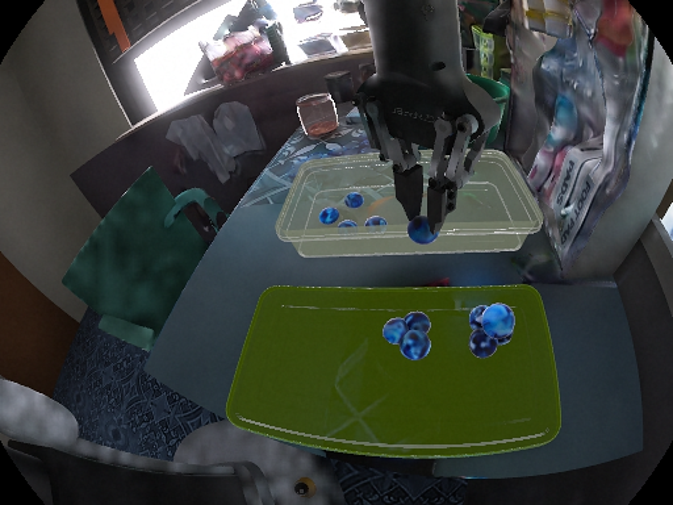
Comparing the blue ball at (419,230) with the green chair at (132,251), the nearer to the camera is the blue ball.
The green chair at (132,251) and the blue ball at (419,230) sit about 91 centimetres from each other.
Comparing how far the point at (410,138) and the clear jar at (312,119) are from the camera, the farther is the clear jar at (312,119).
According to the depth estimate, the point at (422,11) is 8 centimetres from the camera.
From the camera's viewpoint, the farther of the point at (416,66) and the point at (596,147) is the point at (596,147).
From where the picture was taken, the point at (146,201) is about 76 centimetres away.
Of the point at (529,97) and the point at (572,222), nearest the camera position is the point at (572,222).
